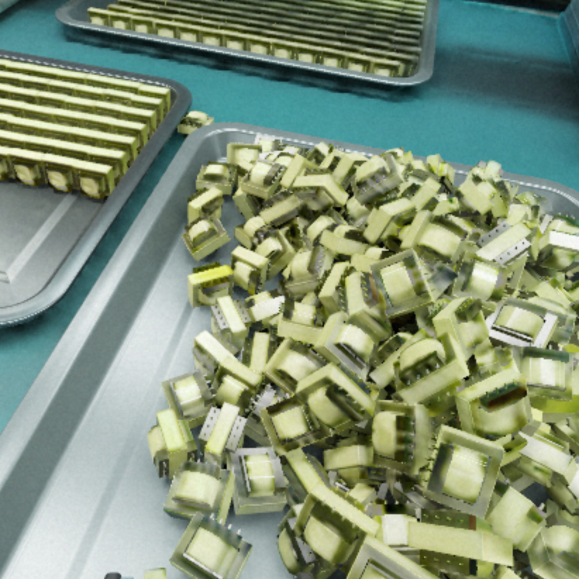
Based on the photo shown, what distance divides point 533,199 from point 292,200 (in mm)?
173

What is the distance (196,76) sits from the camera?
49.9 centimetres

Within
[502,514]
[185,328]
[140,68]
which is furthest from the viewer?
[140,68]

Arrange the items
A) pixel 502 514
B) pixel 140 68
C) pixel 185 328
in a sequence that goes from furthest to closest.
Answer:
pixel 140 68 → pixel 185 328 → pixel 502 514

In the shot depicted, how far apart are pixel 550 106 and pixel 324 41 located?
0.226 metres

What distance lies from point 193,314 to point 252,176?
9.8 centimetres

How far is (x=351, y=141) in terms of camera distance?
45.0 centimetres

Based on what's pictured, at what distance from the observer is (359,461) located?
0.211 meters

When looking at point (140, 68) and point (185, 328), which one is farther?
point (140, 68)

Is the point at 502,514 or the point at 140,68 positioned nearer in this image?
the point at 502,514

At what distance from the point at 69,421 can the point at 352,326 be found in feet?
0.455

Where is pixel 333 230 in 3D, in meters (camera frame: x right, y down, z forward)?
(0.023, -0.032, 0.289)

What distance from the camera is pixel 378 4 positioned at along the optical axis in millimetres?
626

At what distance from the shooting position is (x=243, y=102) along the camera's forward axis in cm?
47.5

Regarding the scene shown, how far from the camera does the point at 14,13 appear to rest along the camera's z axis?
55.8cm

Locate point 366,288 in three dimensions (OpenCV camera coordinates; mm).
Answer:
(33, -1, 236)

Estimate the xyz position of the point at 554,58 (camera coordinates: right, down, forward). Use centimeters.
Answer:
(29.1, -25.8, 61.8)

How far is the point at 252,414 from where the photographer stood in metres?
0.234

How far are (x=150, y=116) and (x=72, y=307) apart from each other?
0.182 m

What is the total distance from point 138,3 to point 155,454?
1.704 ft

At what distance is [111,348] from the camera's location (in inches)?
10.53

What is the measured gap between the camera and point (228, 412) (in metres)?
0.234
